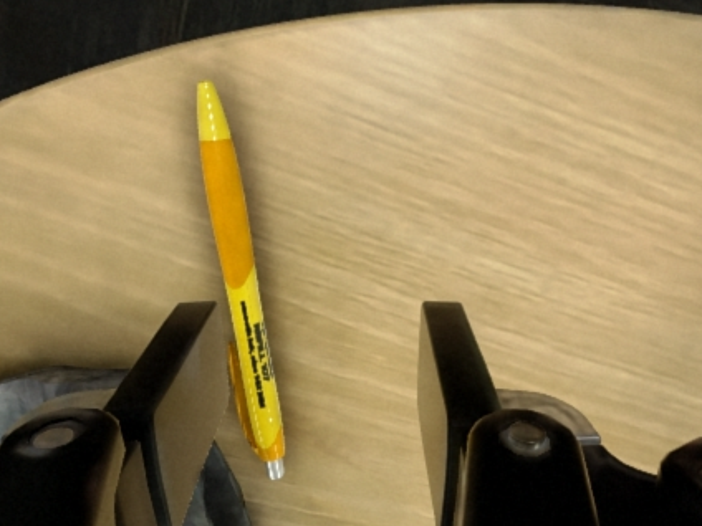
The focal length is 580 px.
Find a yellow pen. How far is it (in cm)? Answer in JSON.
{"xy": [219, 156], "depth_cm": 16.8}
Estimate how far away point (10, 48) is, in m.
0.85
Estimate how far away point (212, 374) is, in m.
0.10
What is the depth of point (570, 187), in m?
0.18
